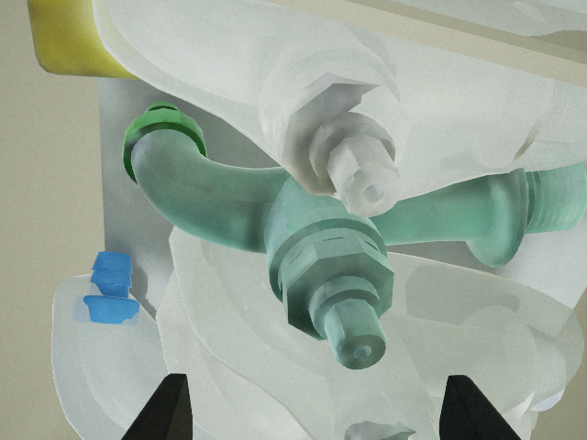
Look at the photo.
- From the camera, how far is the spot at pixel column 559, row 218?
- 16.0 cm
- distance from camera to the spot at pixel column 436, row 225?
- 15.4 cm
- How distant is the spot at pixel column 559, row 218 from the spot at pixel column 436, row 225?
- 3.0 cm
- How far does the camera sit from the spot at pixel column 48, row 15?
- 14.8 cm
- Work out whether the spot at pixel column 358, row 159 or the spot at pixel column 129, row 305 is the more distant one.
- The spot at pixel column 129, row 305
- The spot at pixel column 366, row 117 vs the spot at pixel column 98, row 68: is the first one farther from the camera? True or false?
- False
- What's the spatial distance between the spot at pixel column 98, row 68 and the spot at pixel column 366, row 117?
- 7.5 cm
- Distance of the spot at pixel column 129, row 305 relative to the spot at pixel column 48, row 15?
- 9.7 cm
